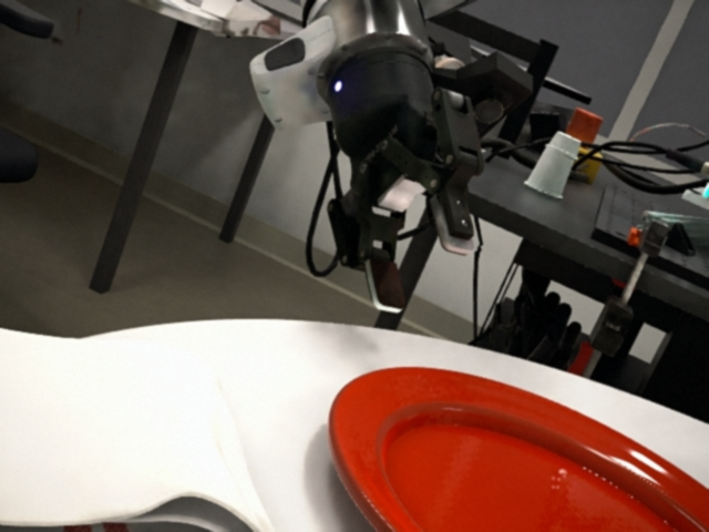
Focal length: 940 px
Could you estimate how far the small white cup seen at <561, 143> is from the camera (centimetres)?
102.0 centimetres.
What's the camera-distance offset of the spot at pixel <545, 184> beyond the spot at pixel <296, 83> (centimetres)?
35.3 centimetres.
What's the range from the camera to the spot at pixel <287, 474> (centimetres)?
43.1 centimetres.
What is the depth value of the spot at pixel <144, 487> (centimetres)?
32.5 centimetres.
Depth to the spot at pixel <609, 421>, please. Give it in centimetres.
66.9 centimetres.
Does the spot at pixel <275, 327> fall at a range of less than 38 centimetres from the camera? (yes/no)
No.
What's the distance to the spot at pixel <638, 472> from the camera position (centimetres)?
54.9 centimetres.
